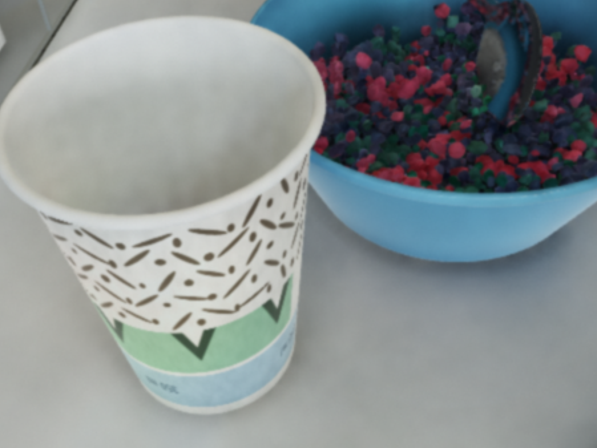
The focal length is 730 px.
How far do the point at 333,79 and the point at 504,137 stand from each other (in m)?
0.084

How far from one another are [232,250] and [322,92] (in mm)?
49

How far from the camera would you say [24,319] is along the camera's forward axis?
29.0 centimetres

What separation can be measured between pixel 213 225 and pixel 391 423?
11.6 cm

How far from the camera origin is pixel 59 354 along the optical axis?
10.95 inches

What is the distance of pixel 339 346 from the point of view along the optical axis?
0.902ft

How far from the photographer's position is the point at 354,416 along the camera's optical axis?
25.5 centimetres

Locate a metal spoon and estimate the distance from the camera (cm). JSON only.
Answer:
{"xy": [507, 53], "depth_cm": 32.3}

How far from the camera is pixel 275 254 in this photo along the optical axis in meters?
0.204

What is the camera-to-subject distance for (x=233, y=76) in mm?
231

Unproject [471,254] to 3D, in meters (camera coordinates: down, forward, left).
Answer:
(0.012, 0.286, -0.068)

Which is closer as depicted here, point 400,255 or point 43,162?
point 43,162

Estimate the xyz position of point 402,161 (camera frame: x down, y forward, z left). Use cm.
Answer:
(-2.6, 30.0, -4.3)

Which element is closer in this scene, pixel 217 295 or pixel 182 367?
pixel 217 295

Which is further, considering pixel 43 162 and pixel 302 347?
pixel 302 347

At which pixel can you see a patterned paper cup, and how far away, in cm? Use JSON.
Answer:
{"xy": [169, 165], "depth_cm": 25.7}

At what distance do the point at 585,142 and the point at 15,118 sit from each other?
21.6 cm

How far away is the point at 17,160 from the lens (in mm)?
194

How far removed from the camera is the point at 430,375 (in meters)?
0.265
